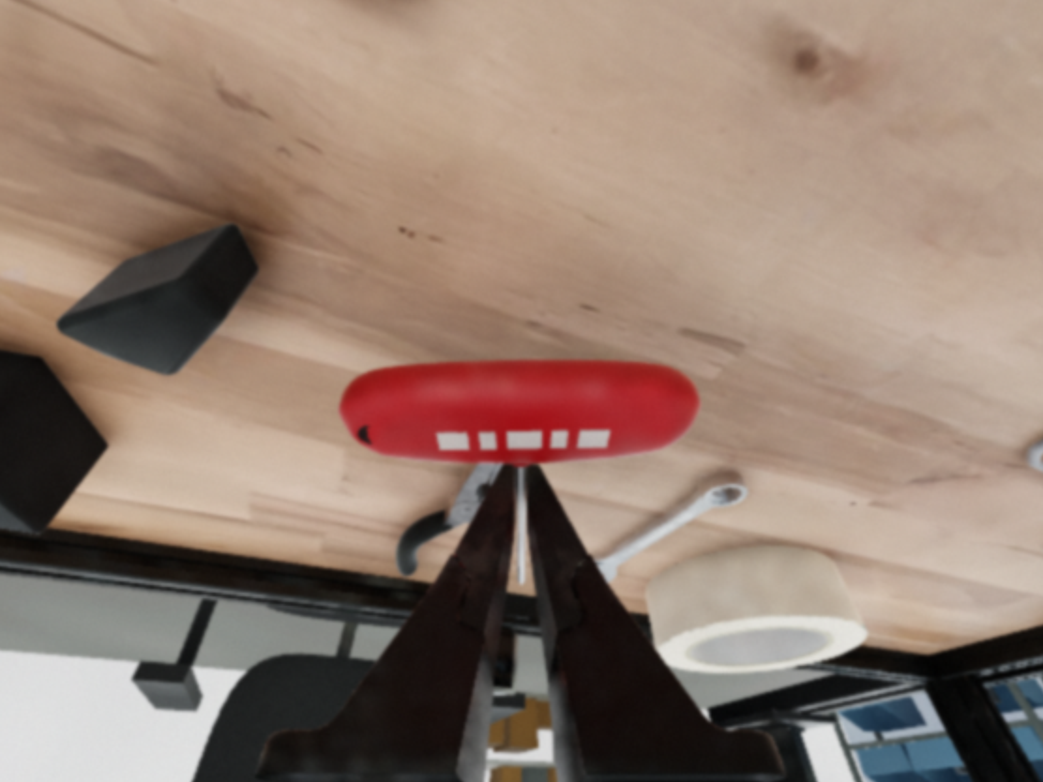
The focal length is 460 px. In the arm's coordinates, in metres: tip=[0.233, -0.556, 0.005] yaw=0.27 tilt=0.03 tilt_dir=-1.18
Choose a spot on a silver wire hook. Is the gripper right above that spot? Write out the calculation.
Silver wire hook: at (1036, 454)
Going straight down, the gripper lands at: (520, 366)
Gap right in the picture ≈ 0.213 m
Gap up in the picture ≈ -0.045 m
Picture right, in the arm's axes = (cos(yaw), sin(yaw)) = (cos(0.27), sin(0.27)) = (0.964, 0.267)
Picture up, in the arm's axes = (-sin(yaw), cos(yaw)) = (-0.267, 0.964)
Move = gap right · picture right + gap up · picture up = 0.213 · (0.964, 0.267) + (-0.045) · (-0.267, 0.964) = (0.217, 0.013) m
Goal = tip + move = (0.233, -0.556) + (0.217, 0.013) = (0.450, -0.543) m
Distance to move = √(0.217² + 0.013²) = 0.217 m
Lined up (within 0.02 m)? 0.217 ≥ 0.02, so no
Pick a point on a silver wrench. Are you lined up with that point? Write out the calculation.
Silver wrench: at (700, 499)
Going straight down, the gripper lands at: (520, 366)
Gap right in the picture ≈ 0.082 m
Gap up in the picture ≈ -0.078 m
Picture right, in the arm's axes = (cos(yaw), sin(yaw)) = (cos(0.27), sin(0.27)) = (0.964, 0.267)
Picture up, in the arm's axes = (-sin(yaw), cos(yaw)) = (-0.267, 0.964)
Move = gap right · picture right + gap up · picture up = 0.082 · (0.964, 0.267) + (-0.078) · (-0.267, 0.964) = (0.100, -0.053) m
Goal = tip + move = (0.233, -0.556) + (0.100, -0.053) = (0.333, -0.609) m
Distance to move = √(0.100² + (-0.053)²) = 0.113 m
Lined up (within 0.02 m)? 0.113 ≥ 0.02, so no
